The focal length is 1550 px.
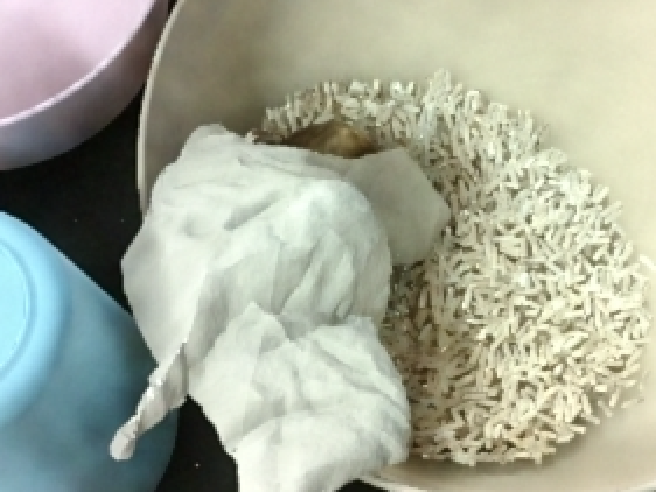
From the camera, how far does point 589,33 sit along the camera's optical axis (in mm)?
443

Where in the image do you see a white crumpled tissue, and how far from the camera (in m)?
(283, 255), 0.371 m

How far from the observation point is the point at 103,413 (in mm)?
376

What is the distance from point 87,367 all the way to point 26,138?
91 mm

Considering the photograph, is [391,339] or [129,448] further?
[391,339]

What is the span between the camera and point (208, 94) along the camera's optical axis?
1.441ft

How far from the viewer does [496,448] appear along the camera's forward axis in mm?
395

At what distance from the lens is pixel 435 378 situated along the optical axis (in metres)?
0.40

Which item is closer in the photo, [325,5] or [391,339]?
[391,339]

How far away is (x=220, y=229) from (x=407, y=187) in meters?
0.06

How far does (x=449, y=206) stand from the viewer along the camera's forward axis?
1.391ft

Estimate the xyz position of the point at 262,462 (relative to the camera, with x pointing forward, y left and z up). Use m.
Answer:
(0.358, 0.015, -0.050)

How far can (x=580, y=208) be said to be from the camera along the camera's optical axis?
42.0cm

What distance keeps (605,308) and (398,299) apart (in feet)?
0.18

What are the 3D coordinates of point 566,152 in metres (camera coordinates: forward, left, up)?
(0.432, -0.067, 0.026)

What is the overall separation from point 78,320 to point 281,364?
0.157 ft

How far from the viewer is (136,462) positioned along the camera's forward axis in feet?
1.32

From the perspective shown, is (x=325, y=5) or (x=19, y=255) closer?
(x=19, y=255)
